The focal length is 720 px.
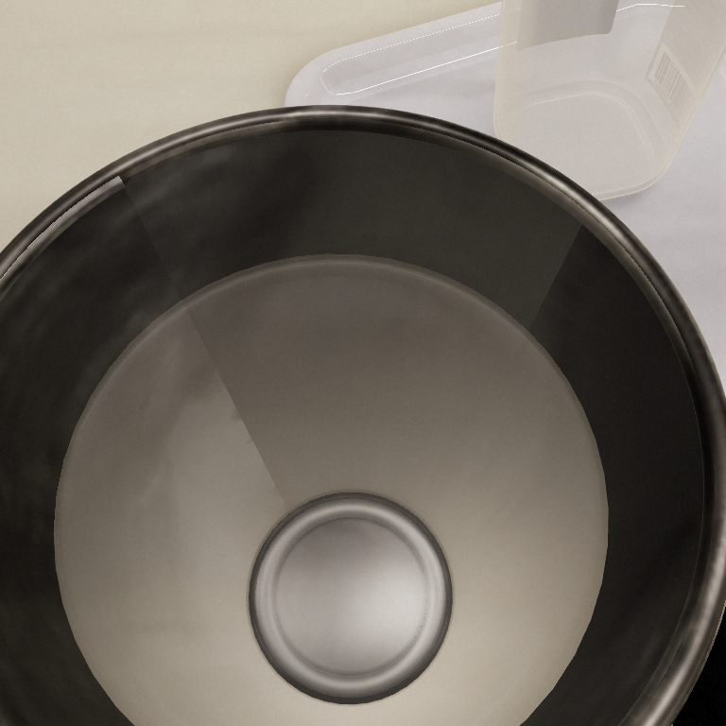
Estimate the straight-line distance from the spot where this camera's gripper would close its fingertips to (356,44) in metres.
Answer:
0.232

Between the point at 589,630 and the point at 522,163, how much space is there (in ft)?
0.202

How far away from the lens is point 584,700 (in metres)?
0.081

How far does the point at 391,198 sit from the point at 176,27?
0.249 meters

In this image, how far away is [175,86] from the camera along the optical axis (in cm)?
29.6

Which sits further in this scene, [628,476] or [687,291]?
[687,291]

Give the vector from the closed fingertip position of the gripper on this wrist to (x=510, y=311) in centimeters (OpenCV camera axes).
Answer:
(2.9, -3.5, 0.1)

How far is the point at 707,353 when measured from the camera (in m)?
0.081

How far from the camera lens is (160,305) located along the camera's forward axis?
11.5 centimetres

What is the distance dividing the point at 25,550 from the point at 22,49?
0.927 feet

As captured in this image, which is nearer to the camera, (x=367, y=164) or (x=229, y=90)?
(x=367, y=164)

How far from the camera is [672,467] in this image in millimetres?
85

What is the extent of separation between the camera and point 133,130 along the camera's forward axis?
0.286 m

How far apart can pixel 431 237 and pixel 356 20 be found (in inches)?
9.31

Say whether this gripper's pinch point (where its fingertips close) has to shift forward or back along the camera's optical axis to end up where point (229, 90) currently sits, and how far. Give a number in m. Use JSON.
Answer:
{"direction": "forward", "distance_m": 0.181}

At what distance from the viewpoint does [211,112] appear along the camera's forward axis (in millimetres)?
290

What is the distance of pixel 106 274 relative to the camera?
0.335ft

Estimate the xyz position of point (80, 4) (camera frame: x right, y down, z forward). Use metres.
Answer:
(-0.124, -0.158, 0.317)

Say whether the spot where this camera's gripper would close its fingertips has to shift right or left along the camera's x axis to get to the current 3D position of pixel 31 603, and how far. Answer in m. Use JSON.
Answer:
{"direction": "left", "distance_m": 0.036}

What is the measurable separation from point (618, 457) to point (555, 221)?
0.034m

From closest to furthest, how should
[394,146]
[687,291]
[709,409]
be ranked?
[709,409] → [394,146] → [687,291]

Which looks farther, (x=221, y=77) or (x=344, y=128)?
(x=221, y=77)

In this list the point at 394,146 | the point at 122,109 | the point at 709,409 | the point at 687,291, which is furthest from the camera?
the point at 122,109

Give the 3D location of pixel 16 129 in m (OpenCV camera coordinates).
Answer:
(-0.138, -0.093, 0.287)

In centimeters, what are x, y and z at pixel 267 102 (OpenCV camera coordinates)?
(-3.8, -10.5, 29.2)

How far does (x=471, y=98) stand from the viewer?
289 millimetres
